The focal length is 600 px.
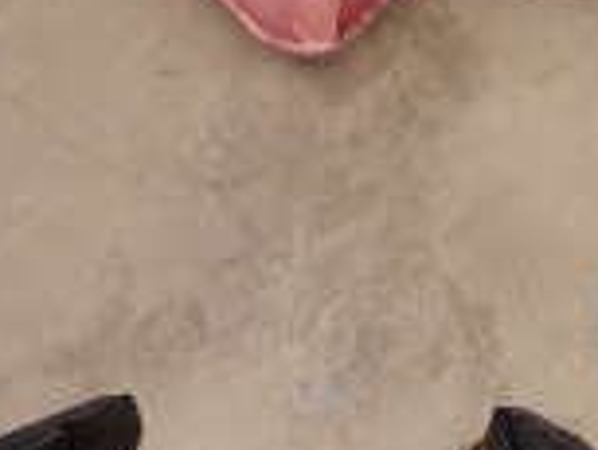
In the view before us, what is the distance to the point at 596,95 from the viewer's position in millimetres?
283

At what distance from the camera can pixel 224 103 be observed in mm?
296

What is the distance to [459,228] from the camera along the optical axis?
0.287 metres

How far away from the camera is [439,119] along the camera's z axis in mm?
289

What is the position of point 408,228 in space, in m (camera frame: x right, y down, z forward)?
(0.057, 0.004, 0.289)

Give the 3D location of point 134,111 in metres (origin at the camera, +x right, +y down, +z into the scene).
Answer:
(-0.068, -0.047, 0.299)

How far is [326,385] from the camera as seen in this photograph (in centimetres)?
29.1

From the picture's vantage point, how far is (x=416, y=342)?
0.946ft

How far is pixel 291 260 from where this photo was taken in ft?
0.962

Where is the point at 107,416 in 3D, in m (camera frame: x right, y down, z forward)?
(-0.038, 0.042, 0.130)

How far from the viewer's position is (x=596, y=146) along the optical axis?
28.3 centimetres

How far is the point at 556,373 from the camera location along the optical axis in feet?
0.929
